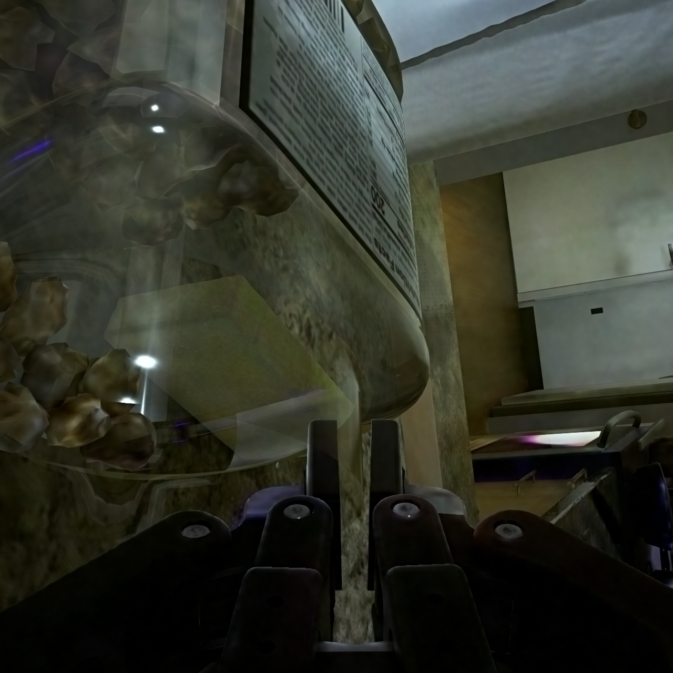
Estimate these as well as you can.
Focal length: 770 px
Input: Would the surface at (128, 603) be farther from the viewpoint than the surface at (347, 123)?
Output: no
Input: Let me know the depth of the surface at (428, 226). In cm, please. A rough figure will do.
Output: ~102 cm
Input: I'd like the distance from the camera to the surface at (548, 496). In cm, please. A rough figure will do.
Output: ~183 cm
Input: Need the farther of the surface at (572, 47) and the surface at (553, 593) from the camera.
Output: the surface at (572, 47)
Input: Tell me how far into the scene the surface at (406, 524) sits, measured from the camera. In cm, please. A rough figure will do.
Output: ~13 cm
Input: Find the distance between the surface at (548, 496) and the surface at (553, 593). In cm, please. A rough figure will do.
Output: ~180 cm
